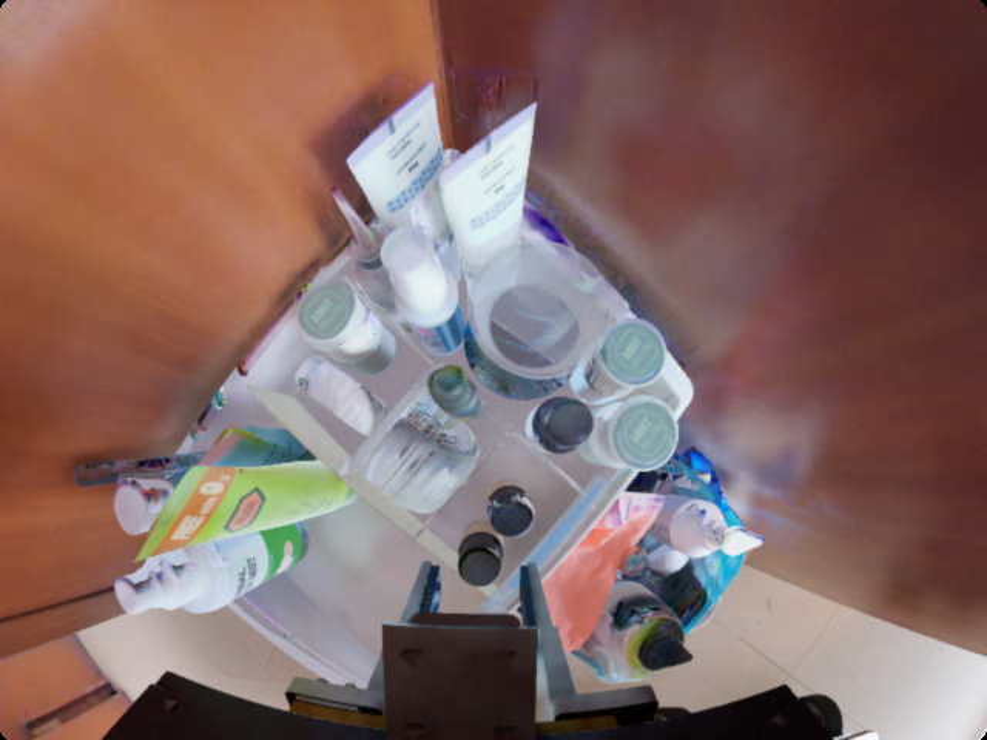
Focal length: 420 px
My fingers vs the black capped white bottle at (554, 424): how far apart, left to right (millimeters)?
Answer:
About 31 millimetres right, I think.
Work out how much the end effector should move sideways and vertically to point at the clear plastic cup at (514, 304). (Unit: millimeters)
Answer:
15 millimetres right and 115 millimetres up, roughly.
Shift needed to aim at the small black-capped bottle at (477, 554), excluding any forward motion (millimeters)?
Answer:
1 millimetre left and 5 millimetres up to line up with the small black-capped bottle at (477, 554).
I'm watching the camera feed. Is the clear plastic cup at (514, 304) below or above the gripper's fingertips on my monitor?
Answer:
The clear plastic cup at (514, 304) appears above the gripper's fingertips in the picture.
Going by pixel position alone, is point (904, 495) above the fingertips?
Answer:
Yes.
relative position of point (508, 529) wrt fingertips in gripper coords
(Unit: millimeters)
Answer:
The move is 13 millimetres right, 17 millimetres up and 17 millimetres forward.
